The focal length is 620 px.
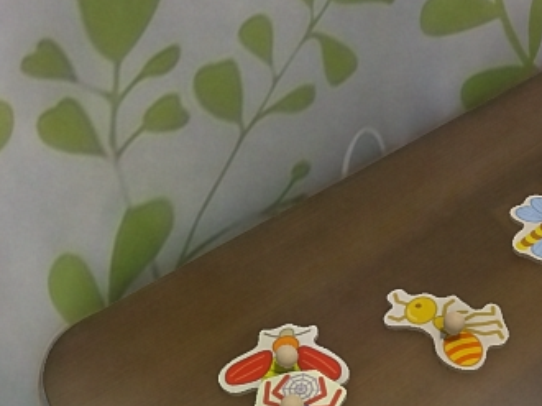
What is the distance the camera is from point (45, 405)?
0.36 metres

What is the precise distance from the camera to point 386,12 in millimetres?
400

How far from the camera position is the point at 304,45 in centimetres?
38.0

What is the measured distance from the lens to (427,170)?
449 millimetres

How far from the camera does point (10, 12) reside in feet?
0.99

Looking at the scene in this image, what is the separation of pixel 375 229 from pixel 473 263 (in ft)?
0.23

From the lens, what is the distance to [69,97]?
344mm

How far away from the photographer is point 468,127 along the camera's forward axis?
481 mm

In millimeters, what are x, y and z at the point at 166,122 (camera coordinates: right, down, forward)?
(-63, -49, 369)

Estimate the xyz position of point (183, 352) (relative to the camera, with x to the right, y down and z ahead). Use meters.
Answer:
(-0.052, 0.089, 0.360)

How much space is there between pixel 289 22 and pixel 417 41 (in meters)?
0.12

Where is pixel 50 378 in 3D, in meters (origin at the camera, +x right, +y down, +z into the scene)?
(-0.138, 0.109, 0.361)

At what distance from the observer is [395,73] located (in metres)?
0.44

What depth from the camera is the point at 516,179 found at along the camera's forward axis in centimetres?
42.4

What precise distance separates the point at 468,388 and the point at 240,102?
0.21 m
